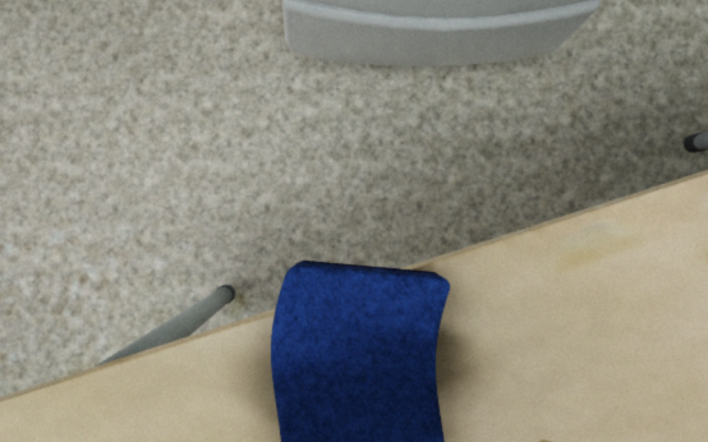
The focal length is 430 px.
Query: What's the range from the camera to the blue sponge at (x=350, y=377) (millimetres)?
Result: Around 168mm.
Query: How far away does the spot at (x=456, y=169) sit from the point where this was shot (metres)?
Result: Around 0.643m.
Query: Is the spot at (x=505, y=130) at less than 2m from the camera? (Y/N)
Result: Y.
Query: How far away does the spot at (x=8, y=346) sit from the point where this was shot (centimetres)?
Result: Around 63.8cm.
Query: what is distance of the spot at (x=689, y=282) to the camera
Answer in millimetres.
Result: Around 191mm.
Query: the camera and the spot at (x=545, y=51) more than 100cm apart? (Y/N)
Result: N.
